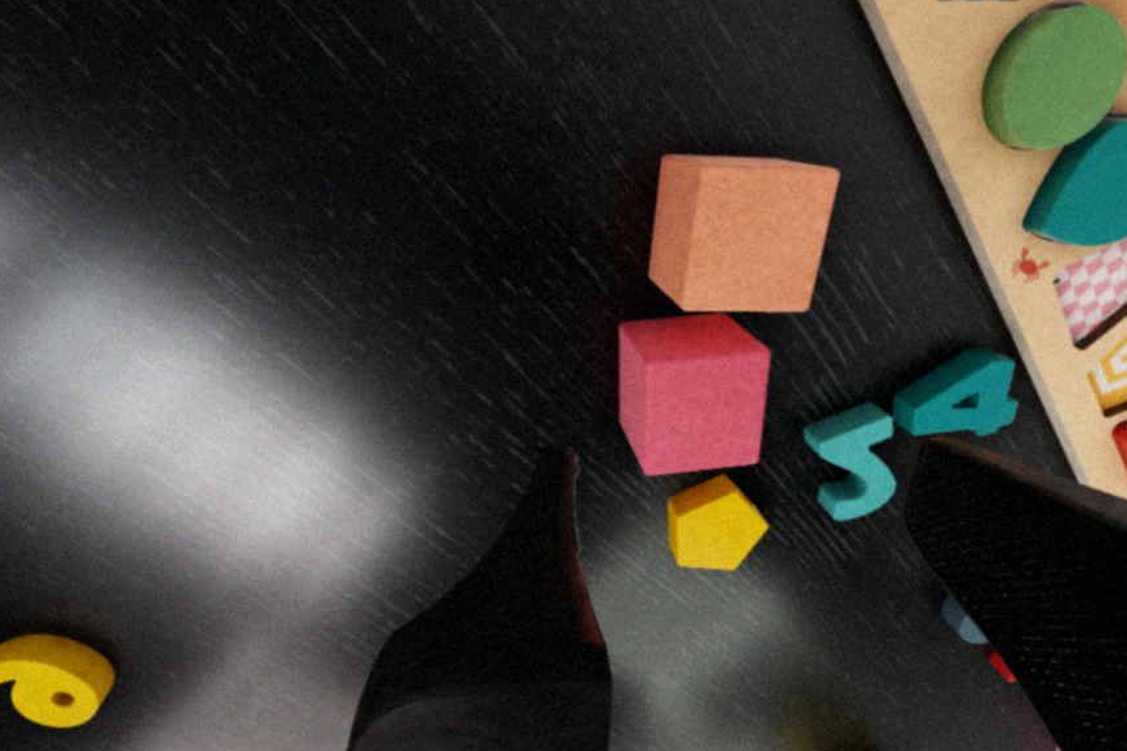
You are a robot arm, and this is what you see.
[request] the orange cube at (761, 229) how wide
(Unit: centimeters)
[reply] 4.5 centimeters
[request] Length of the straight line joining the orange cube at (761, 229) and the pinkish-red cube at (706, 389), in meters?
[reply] 0.043 meters
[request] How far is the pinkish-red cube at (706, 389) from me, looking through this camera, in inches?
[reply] 6.6 inches
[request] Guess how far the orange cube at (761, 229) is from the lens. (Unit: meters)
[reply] 0.149 meters
